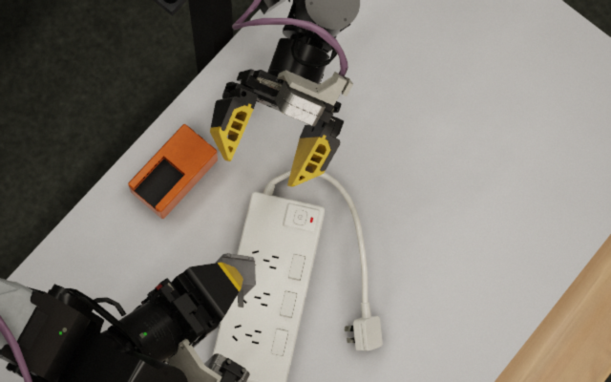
In this image, the depth of the orange box near 184,168 is roughly 1.47 m.
In this image, the depth of the point at 520,180 is roughly 1.51 m.
In this image, the depth of the point at 374,110 is roughly 1.53 m.
In this image, the depth of the point at 212,173 is roughly 1.50 m.
